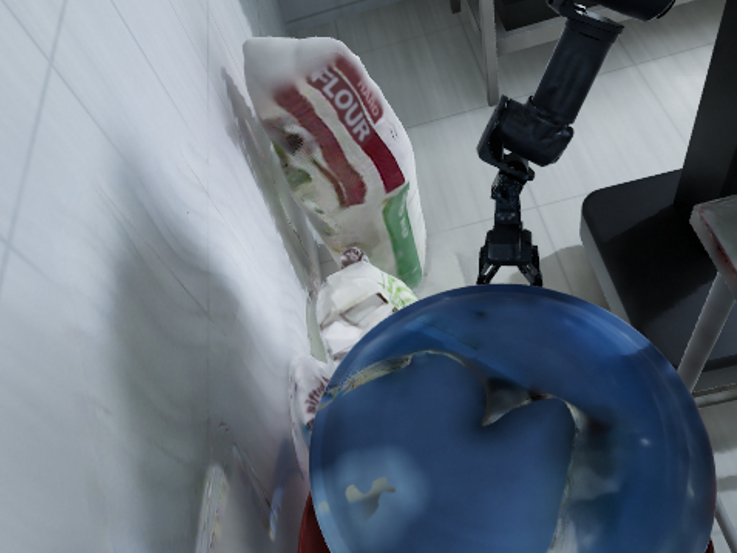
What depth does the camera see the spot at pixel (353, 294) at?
1571 millimetres
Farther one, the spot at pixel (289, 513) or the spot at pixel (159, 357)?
the spot at pixel (289, 513)
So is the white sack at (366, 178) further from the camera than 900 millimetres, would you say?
yep
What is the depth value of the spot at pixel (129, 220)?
769 millimetres
